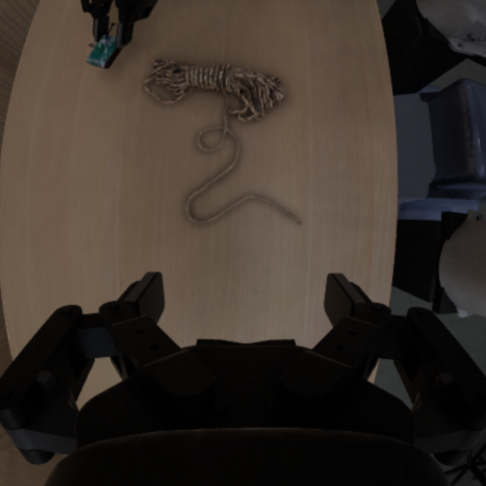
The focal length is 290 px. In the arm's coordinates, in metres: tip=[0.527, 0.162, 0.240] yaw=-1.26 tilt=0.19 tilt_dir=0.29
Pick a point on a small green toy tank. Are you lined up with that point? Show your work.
Small green toy tank: at (106, 46)
Going straight down, the gripper lands at: (242, 245)
Error right in the image ~ -0.180 m
Error up in the image ~ 0.269 m
Image right, in the arm's axes = (cos(yaw), sin(yaw)) = (cos(-1.26), sin(-1.26)) = (0.306, -0.952)
Image up, in the arm's axes = (-sin(yaw), cos(yaw)) = (0.952, 0.306)
Move = error right * image right + error up * image up = -0.180 * (0.306, -0.952) + 0.269 * (0.952, 0.306) = (0.201, 0.254) m
Target = tip + move = (0.527, 0.162) + (0.201, 0.254) = (0.728, 0.416) m
Distance to move = sqrt(0.201**2 + 0.254**2) = 0.324 m
Lined up (within 0.02 m)? 0.324 >= 0.02, so no
